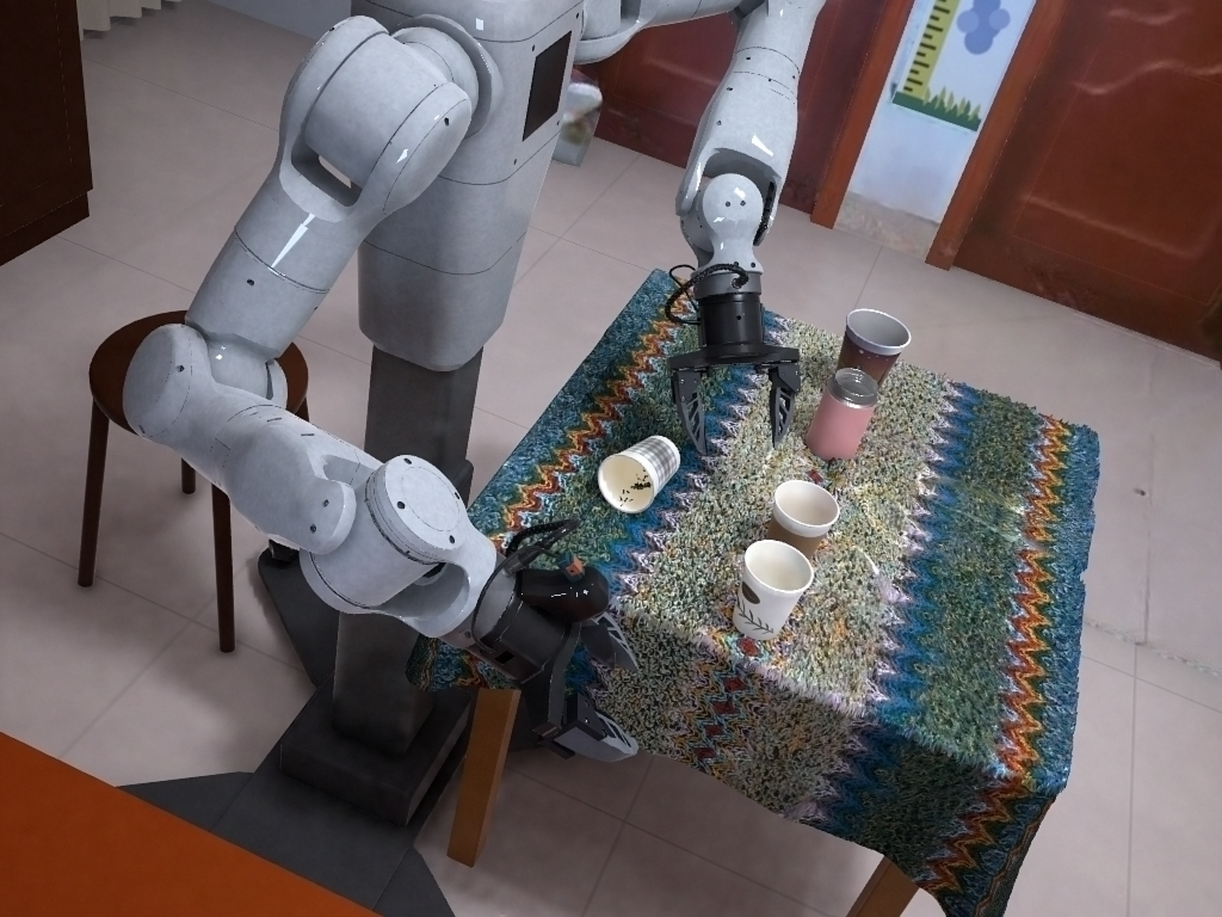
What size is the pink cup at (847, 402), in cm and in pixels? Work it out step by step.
Real size ~ 12.2 cm
Edge pixels: (825, 459), (861, 370)
Apparent size = sqrt((861 - 825)**2 + (459 - 370)**2) = 96 px
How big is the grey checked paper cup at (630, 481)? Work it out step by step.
Real size ~ 10.4 cm
Edge pixels: (602, 495), (680, 457)
Apparent size = sqrt((680 - 602)**2 + (495 - 457)**2) = 87 px
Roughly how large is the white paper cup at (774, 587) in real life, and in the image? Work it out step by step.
Real size ~ 10.5 cm
Edge pixels: (764, 639), (783, 543)
Apparent size = sqrt((783 - 764)**2 + (639 - 543)**2) = 98 px
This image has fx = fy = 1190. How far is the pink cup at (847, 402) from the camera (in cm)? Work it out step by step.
Distance from the camera = focal length * real size / apparent size = 1190 * 12.2 / 96 = 151.2 cm
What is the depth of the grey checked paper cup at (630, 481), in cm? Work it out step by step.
Distance from the camera = focal length * real size / apparent size = 1190 * 10.4 / 87 = 142.3 cm
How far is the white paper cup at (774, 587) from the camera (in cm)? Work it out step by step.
Distance from the camera = focal length * real size / apparent size = 1190 * 10.5 / 98 = 127.5 cm
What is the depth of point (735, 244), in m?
1.286
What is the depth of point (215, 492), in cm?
178.7
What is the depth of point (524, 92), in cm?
106.6
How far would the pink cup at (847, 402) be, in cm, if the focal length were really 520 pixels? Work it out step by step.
Distance from the camera = focal length * real size / apparent size = 520 * 12.2 / 96 = 66.1 cm
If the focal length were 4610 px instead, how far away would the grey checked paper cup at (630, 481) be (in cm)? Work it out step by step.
Distance from the camera = focal length * real size / apparent size = 4610 * 10.4 / 87 = 551.1 cm
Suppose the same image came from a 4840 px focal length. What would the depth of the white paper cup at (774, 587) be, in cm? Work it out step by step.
Distance from the camera = focal length * real size / apparent size = 4840 * 10.5 / 98 = 518.6 cm
